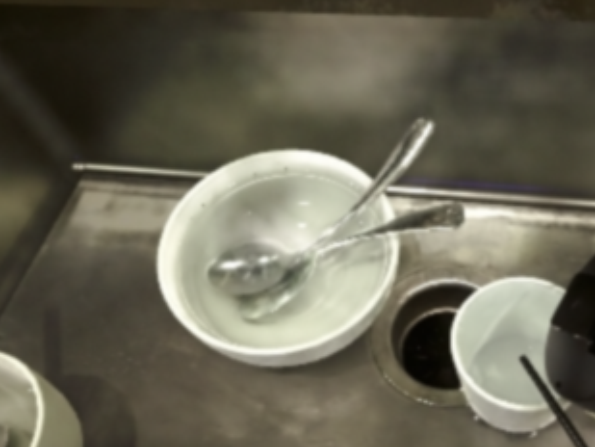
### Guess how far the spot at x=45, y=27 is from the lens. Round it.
It's about 46 centimeters away.

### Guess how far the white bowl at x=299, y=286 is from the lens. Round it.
It's about 38 centimeters away.

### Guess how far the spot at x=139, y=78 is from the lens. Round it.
It's about 47 centimeters away.

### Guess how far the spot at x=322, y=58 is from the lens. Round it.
It's about 40 centimeters away.

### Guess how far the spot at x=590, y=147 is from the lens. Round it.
It's about 38 centimeters away.

